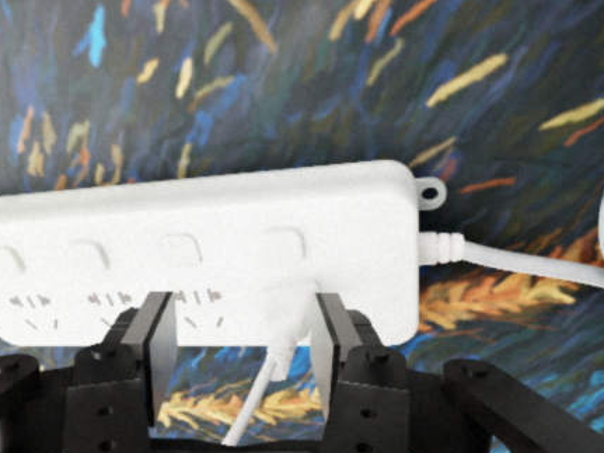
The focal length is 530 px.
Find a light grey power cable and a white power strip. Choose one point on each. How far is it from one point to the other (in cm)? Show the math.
Light grey power cable: at (596, 275), depth ≈ 20.2 cm
White power strip: at (24, 292), depth ≈ 24.9 cm
Difference in the image plane ≈ 23.6 cm
Depth difference = 24.9 - 20.2 = 4.7 cm
Total distance = √(difference in the image plane² + depth difference²) = √(23.6² + 4.7²) = 24.1 cm
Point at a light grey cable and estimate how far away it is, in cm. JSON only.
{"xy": [269, 366], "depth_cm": 18.0}
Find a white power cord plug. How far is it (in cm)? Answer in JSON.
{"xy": [296, 303], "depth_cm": 20.2}
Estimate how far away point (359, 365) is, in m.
0.108
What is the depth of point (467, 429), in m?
0.105
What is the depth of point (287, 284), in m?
0.211
